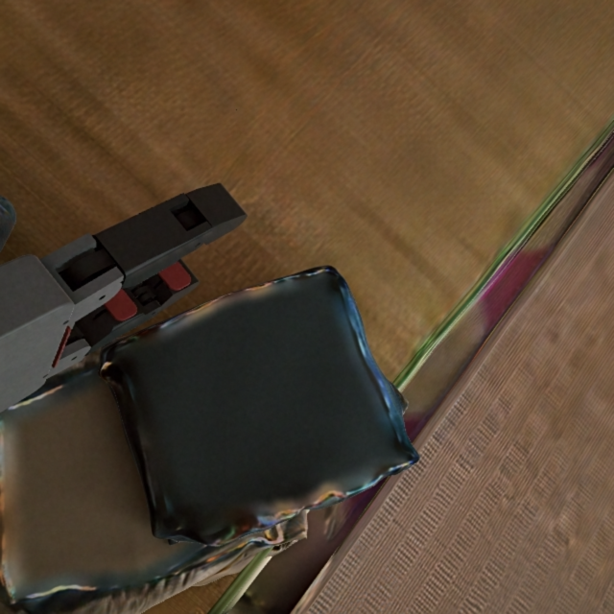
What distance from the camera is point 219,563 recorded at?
1.976 ft

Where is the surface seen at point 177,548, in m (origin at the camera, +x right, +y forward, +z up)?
(-0.138, 0.588, -0.257)

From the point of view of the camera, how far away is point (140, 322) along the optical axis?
22.28 inches

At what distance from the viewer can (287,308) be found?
2.067 feet

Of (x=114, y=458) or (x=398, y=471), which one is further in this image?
(x=398, y=471)

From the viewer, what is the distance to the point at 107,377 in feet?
1.88

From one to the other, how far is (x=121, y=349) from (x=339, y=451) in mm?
265

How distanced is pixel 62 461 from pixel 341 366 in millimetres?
315

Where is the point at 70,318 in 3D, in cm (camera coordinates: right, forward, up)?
(-17.2, 40.1, -0.8)

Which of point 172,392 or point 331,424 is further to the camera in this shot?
point 331,424

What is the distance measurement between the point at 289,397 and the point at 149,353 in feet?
0.53

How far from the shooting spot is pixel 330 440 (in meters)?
0.63

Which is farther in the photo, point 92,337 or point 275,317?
point 275,317

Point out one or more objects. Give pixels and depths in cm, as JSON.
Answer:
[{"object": "dark folded garment", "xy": [247, 458], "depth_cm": 60.2}]

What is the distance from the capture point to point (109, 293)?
416 mm

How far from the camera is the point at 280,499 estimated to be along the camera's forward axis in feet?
1.95

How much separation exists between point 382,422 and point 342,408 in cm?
5.3

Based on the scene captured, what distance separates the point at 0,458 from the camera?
560mm
